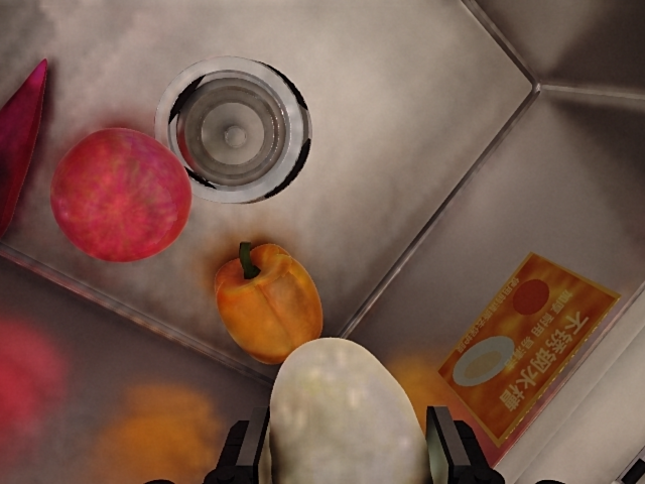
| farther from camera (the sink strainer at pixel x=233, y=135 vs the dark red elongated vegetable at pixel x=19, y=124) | the sink strainer |
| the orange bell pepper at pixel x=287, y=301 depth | 15.0 inches |
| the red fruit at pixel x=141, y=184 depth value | 12.6 inches |
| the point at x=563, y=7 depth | 13.6 inches |
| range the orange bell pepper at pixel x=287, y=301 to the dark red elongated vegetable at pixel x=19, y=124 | 8.1 inches |
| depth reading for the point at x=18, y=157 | 13.3 inches |
